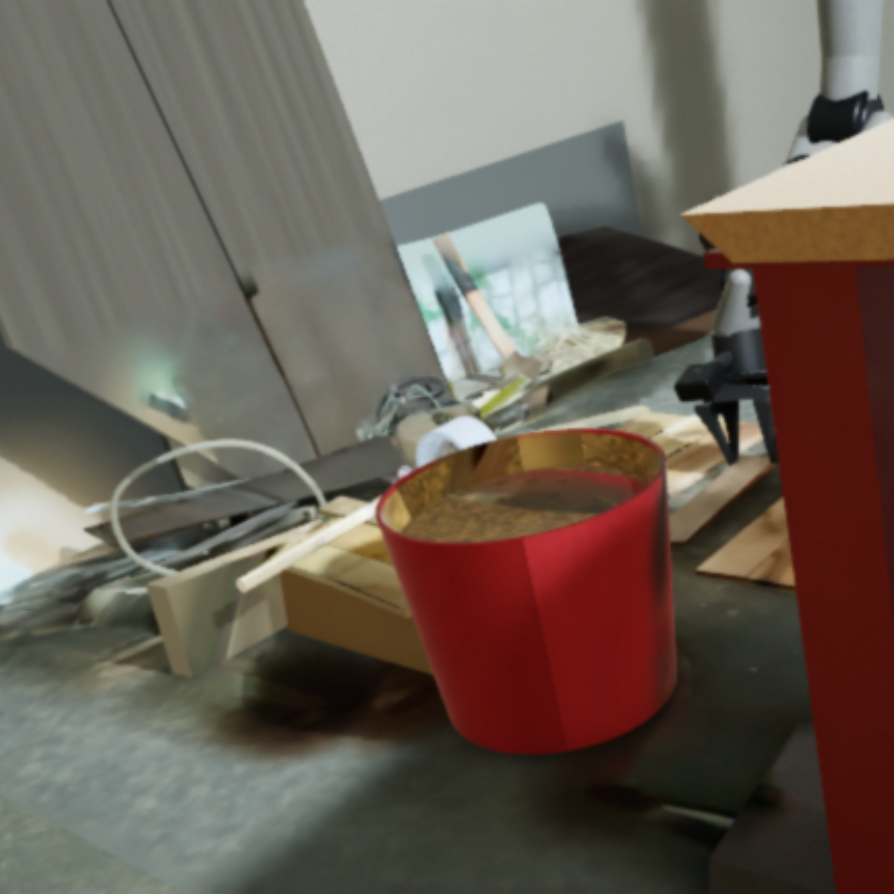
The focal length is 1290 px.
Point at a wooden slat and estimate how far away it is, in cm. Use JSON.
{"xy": [741, 477], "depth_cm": 137.4}
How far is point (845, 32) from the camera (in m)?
1.498
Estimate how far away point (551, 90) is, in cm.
222.1
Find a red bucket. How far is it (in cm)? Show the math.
Location: (524, 518)
Endpoints: (408, 602), (672, 582)
Apparent size = √((672 − 408)² + (602 − 582)²) = 265 px
Actual size ≈ 20.3 cm
Depth = focal length × actual size ÷ apparent size = 1290 × 20.3 ÷ 265 = 98.8 cm
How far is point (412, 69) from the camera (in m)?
1.979
